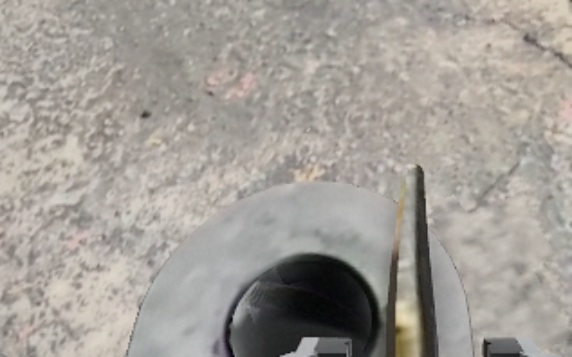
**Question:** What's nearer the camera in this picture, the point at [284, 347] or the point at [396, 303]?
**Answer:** the point at [396, 303]

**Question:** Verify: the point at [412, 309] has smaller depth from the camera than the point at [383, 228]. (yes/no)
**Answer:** yes

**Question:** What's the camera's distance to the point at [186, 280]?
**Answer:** 28.3cm

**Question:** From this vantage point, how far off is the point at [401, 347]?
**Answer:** 23.3cm

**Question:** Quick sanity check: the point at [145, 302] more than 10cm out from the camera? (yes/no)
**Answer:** yes

